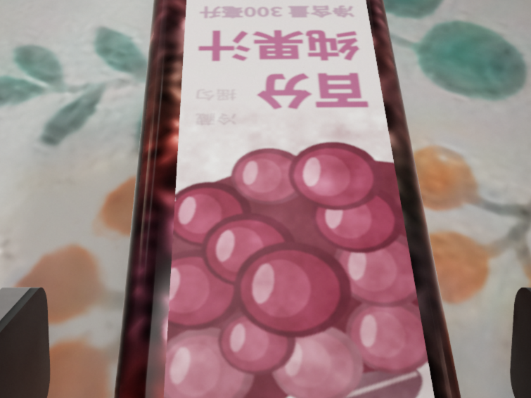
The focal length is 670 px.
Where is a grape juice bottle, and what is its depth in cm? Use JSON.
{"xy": [287, 314], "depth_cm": 10.9}
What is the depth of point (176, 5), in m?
0.152
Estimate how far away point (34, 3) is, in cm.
23.8
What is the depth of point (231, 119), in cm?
13.3
